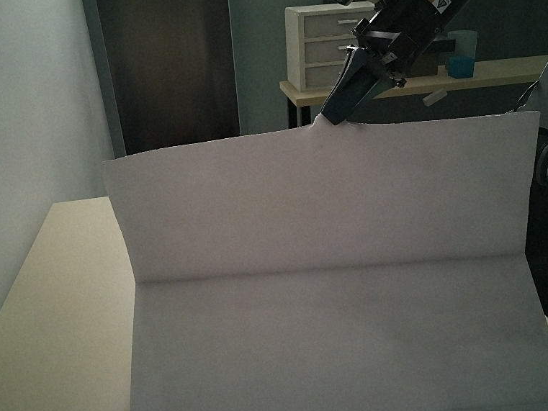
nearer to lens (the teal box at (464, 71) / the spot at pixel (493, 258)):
spot at pixel (493, 258)
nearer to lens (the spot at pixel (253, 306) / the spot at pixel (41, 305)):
spot at pixel (253, 306)
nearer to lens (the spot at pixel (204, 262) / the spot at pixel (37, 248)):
spot at pixel (204, 262)
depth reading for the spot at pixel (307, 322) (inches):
22.1
